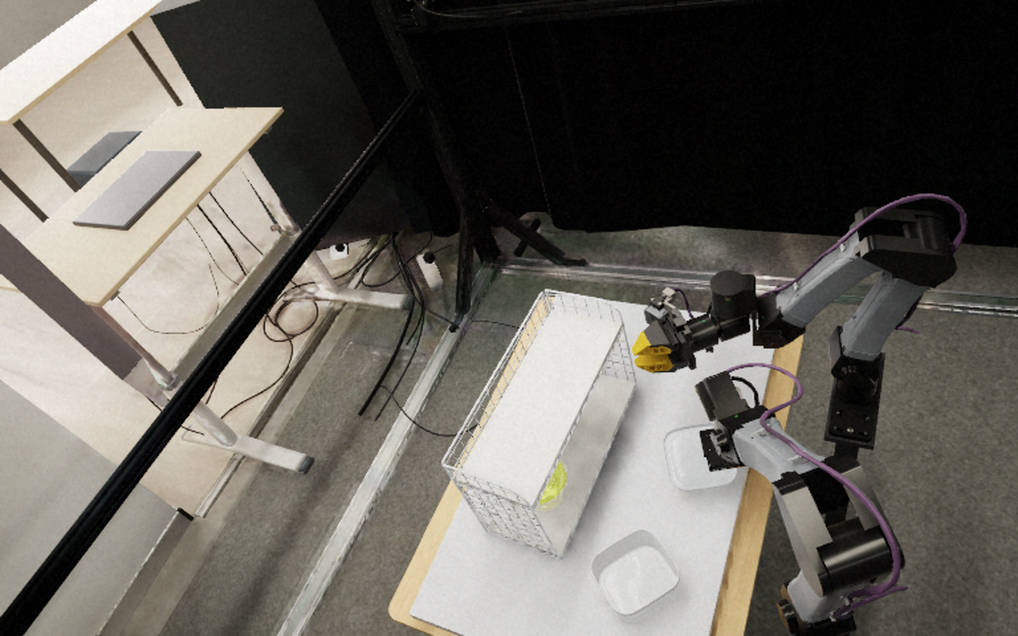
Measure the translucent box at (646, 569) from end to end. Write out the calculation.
Actual size ≈ 13.4 cm
Edge pixels: (604, 597), (670, 555)
Size in the image = sqrt((670 - 604)^2 + (597 - 555)^2) = 78 px
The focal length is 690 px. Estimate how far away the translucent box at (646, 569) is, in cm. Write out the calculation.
Distance = focal length * actual size / size in the image = 690 * 13.4 / 78 = 118.5 cm
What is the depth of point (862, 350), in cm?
114.0
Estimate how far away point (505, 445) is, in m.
1.166
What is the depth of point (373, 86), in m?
2.119
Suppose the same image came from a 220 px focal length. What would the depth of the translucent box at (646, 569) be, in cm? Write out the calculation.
Distance = focal length * actual size / size in the image = 220 * 13.4 / 78 = 37.8 cm
